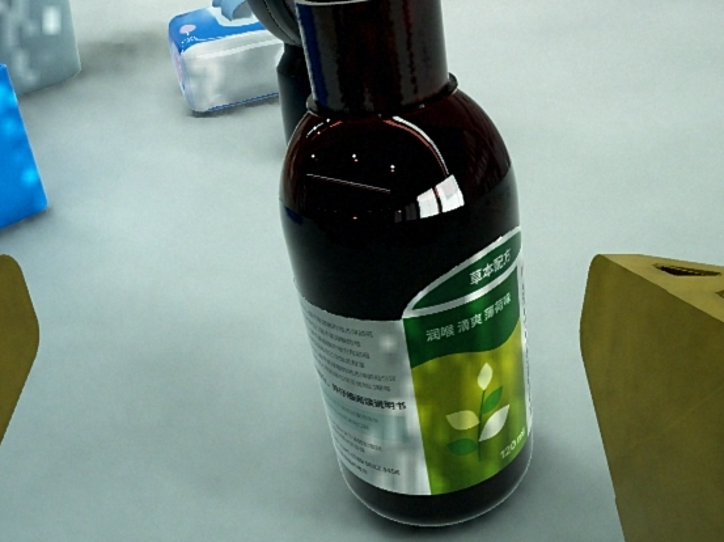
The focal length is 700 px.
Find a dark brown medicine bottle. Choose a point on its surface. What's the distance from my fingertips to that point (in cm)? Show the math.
Where the fingertips would meet: at (307, 295), depth ≈ 9.0 cm
Dark brown medicine bottle: at (440, 440), depth ≈ 14.1 cm
Forward = object depth − fingertip depth = 14.1 − 9.0 = 5.1 cm
Right of the fingertips ≈ 2.1 cm
Down from the fingertips ≈ 3.4 cm
Total distance = √(forward² + right² + down²) = √(5.1² + 2.1² + 3.4²) = 6.5 cm
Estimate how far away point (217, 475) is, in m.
0.181
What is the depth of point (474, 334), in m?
0.132
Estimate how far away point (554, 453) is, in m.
0.172
